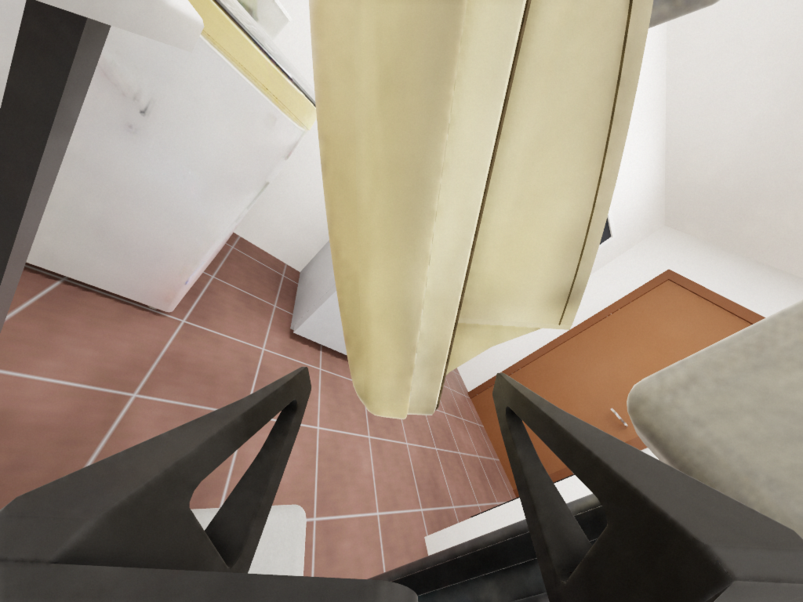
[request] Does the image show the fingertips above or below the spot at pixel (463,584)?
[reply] In the image, the fingertips are above the spot at pixel (463,584).
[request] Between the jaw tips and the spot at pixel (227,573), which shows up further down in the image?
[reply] The spot at pixel (227,573) is further down in the image.
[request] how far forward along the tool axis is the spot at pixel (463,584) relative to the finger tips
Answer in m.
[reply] Around 0.012 m forward.
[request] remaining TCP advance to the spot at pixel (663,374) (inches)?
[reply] Roughly 0.8 in ahead of the tips.
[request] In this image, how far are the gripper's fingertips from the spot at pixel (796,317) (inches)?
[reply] Around 7.4 in, I'd say.
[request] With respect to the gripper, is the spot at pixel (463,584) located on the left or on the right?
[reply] That's right.
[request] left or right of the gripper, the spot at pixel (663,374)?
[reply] Right, judging by the image.
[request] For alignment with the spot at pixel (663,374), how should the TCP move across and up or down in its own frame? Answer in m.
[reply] It's 0.146 m right and 0.011 m down.
